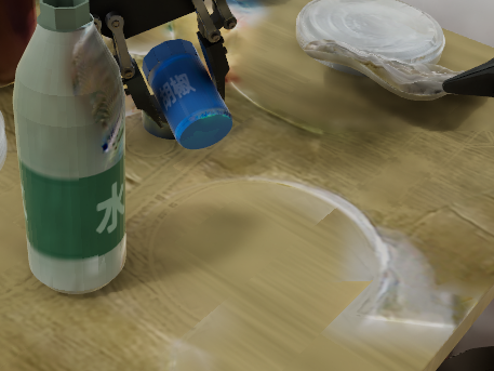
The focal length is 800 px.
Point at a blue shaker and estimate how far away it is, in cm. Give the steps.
Pixel: (174, 70)
Edge pixels: (161, 43), (212, 144)
Size in the image = √((212 - 161)² + (144 - 43)²) = 113 px
Real size ≈ 8.1 cm
Depth = focal length × real size / size in the image = 800 × 8.1 / 113 = 57.3 cm
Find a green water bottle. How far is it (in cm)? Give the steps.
Pixel: (91, 243)
Edge pixels: (16, 141), (125, 141)
Size in the image = 125 - 16 = 109 px
Real size ≈ 5.7 cm
Depth = focal length × real size / size in the image = 800 × 5.7 / 109 = 41.8 cm
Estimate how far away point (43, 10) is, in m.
0.39
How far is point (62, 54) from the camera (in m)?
0.39
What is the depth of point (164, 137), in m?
0.61
